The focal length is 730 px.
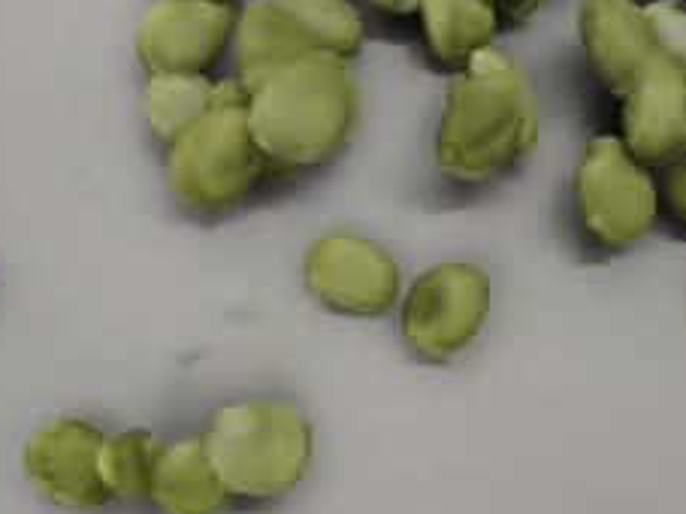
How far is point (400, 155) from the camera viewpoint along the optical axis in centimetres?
17.3

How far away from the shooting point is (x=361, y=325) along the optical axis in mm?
170

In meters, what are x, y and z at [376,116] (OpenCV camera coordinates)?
(0.009, -0.032, 0.174)

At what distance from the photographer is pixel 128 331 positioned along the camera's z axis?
17.4 centimetres

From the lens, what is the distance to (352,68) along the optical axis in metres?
0.175

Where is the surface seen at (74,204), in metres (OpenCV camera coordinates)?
(-0.062, -0.012, 0.178)

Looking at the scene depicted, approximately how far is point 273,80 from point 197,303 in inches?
2.13

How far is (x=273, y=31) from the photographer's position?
0.161m

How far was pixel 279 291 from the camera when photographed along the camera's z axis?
172 millimetres

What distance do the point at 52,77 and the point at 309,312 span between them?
82mm

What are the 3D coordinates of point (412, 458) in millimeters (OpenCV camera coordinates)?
(17, 47, 167)

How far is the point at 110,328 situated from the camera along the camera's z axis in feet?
0.573

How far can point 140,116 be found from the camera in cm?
17.8

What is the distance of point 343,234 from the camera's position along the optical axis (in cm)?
16.7

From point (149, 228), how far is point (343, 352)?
54 mm
